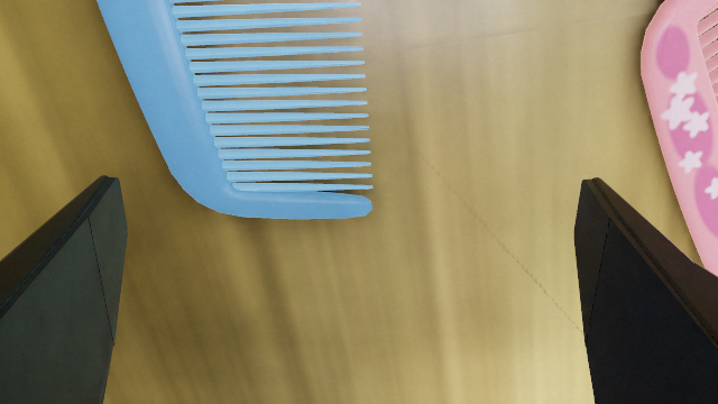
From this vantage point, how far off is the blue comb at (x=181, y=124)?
145 millimetres
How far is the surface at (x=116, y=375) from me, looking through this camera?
189 millimetres
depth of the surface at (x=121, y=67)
143 millimetres
